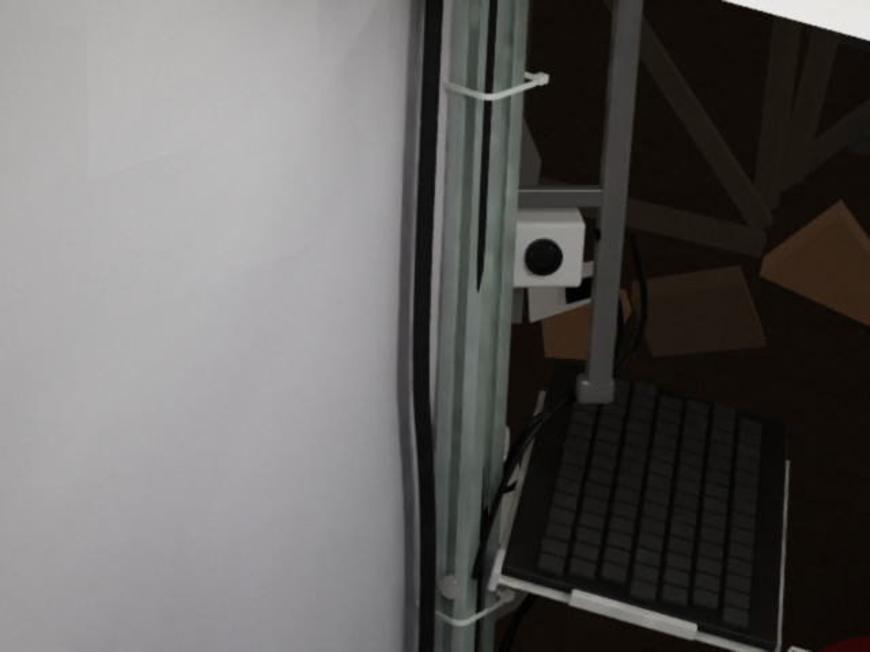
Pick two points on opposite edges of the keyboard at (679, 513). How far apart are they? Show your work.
True size ≈ 17.5 cm
Endpoints: (518, 474), (785, 540)
Size in pixels = √((785 − 518)² + (540 − 474)²) = 275 px
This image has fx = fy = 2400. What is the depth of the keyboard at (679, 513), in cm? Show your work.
Depth = focal length × true size / size in pixels = 2400 × 17.5 / 275 = 152.7 cm
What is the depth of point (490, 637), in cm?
147.3
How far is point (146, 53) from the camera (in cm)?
114.0
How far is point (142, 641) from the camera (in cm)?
127.4
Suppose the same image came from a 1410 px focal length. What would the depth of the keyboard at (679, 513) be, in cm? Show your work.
Depth = focal length × true size / size in pixels = 1410 × 17.5 / 275 = 89.7 cm
